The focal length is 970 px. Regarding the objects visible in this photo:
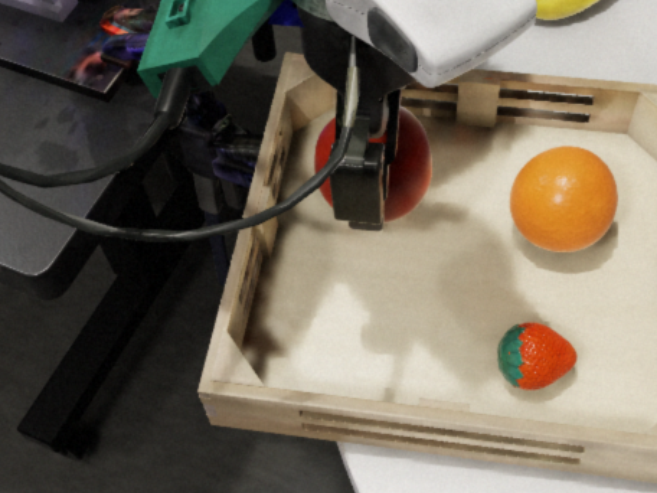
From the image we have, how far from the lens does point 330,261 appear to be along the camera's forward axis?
68.9cm

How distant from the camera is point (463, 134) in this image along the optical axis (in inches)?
29.31

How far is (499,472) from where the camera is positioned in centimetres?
60.5

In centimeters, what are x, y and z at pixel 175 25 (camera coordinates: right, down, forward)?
(-7.2, -10.4, 45.9)

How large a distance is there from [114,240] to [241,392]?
79.1 cm

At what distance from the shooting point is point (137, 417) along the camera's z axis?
1448mm

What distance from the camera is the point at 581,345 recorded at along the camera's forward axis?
2.108 feet

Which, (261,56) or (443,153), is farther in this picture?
(261,56)

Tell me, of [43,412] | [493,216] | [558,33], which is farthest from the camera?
[43,412]

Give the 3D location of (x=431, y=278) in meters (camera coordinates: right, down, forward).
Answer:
(0.072, 0.023, 0.677)

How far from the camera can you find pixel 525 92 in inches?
28.58

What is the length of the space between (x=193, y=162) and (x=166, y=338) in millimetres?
725

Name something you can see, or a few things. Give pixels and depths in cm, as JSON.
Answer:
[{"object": "red strawberry", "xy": [525, 358], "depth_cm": 60.1}, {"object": "orange fruit", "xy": [552, 208], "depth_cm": 63.1}]

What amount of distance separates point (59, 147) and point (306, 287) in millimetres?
236

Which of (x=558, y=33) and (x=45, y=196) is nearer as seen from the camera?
(x=45, y=196)

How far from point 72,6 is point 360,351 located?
0.402 metres

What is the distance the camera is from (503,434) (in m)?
0.568

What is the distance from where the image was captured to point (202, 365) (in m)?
1.488
